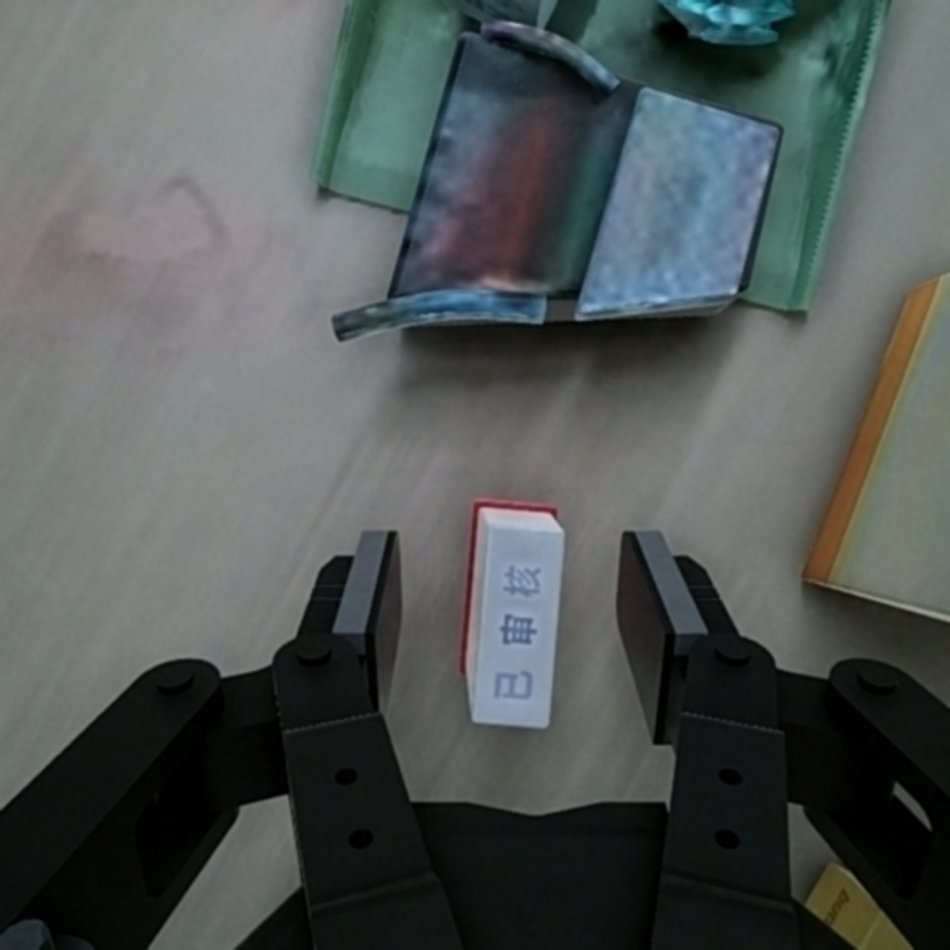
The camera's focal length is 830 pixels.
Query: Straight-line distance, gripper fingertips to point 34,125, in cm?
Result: About 16.2 centimeters from point 34,125.
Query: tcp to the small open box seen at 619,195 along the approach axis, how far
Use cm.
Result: 4.0 centimeters along the approach axis.
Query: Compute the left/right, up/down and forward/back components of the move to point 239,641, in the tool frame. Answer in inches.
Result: The TCP reaches point 239,641 after a tool-frame translation of 2.5 inches to the left, 1.4 inches down and 1.2 inches forward.
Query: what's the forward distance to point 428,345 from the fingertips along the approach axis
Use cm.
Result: 5.9 centimeters forward.
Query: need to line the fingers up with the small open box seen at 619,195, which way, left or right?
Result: Easy: right.
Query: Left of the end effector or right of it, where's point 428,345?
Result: Confirmed: left.
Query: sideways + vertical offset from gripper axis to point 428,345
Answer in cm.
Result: Go 1.8 centimeters to the left and 3.2 centimeters up.
